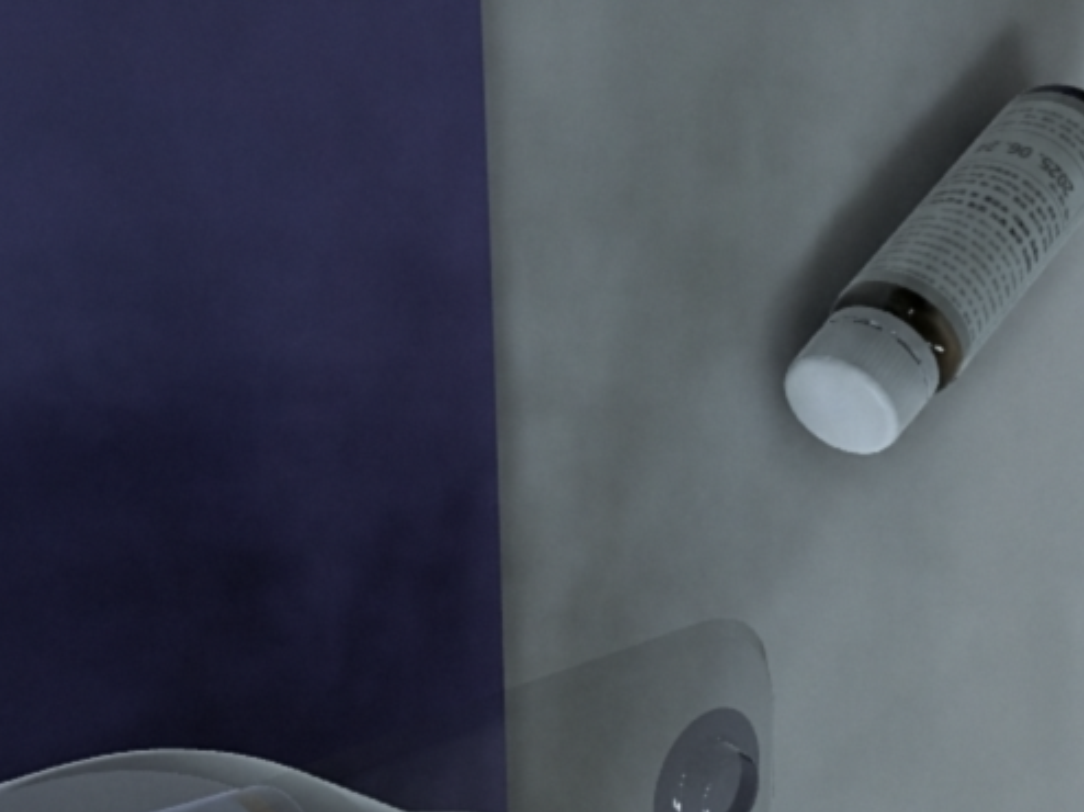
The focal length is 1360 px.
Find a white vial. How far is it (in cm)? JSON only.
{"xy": [1010, 242], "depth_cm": 22.6}
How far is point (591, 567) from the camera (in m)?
0.213
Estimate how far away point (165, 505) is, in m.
0.162
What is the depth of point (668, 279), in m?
0.211
